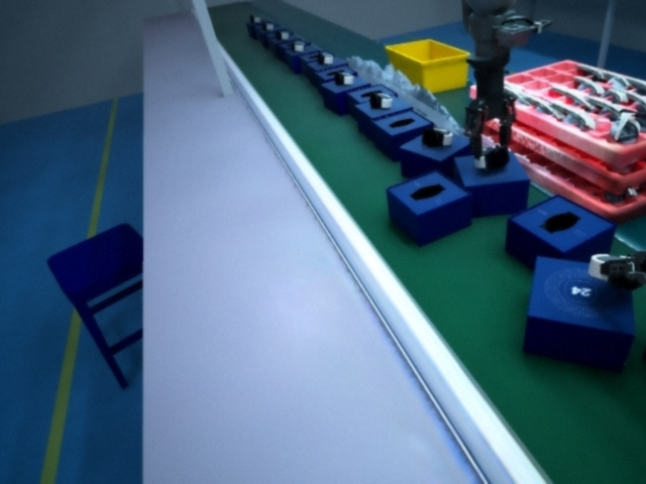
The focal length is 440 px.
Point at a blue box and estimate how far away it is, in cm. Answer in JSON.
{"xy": [442, 209], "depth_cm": 80.2}
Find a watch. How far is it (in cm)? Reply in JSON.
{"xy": [490, 159], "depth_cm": 83.7}
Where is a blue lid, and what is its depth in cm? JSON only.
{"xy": [566, 322], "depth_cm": 55.1}
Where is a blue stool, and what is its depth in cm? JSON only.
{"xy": [109, 265], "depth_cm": 149.3}
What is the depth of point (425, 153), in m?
0.965
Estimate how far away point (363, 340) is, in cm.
66.0
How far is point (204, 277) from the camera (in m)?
0.822
